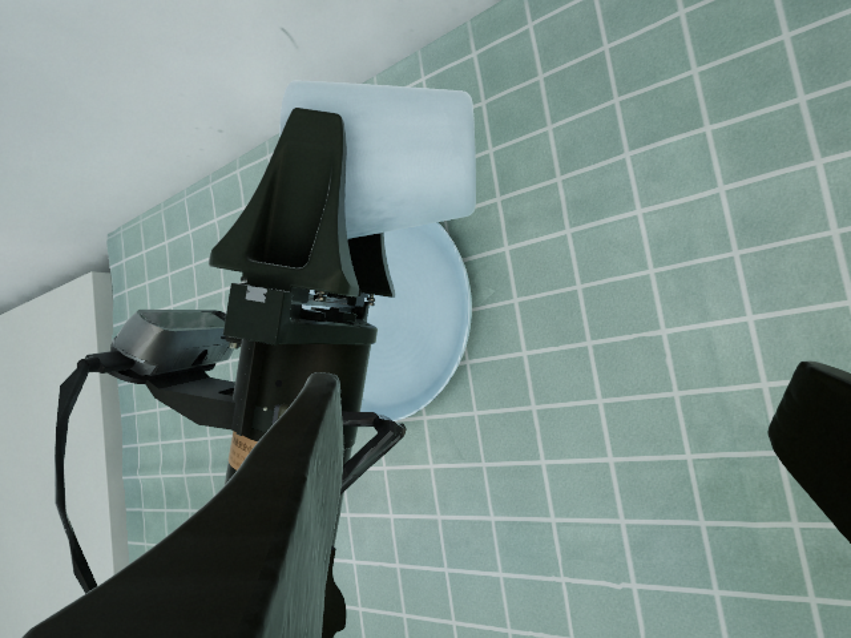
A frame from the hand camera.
tool tip to pixel <197, 65> along axis:
376 millimeters
lateral correction for pixel <427, 279>:
left 6 millimeters
pixel <197, 65> left-right relation to gripper:
left
fingertip distance (pixel <380, 630>):
409 millimeters
gripper line to pixel <197, 65>, vertical (wrist cam):
up 52 millimeters
approach-axis distance from the fingertips to pixel <427, 279>:
290 millimeters
